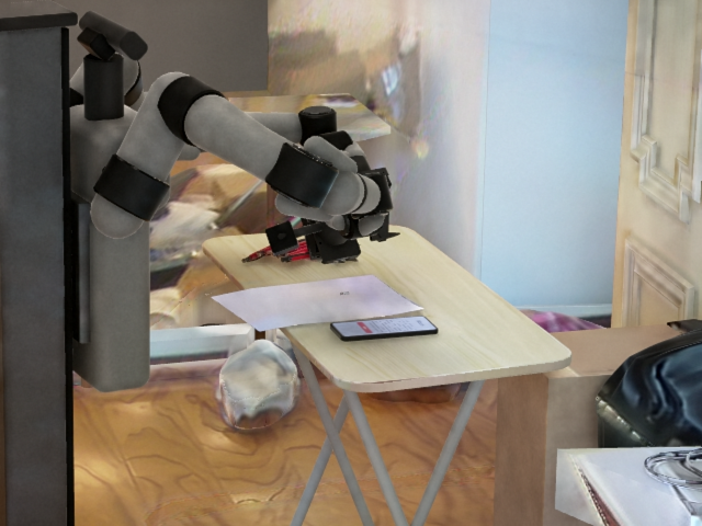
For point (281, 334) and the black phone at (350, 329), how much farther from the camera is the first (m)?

1.83

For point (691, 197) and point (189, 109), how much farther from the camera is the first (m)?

0.89

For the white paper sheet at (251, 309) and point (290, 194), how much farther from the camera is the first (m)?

0.59

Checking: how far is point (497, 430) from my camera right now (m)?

4.40

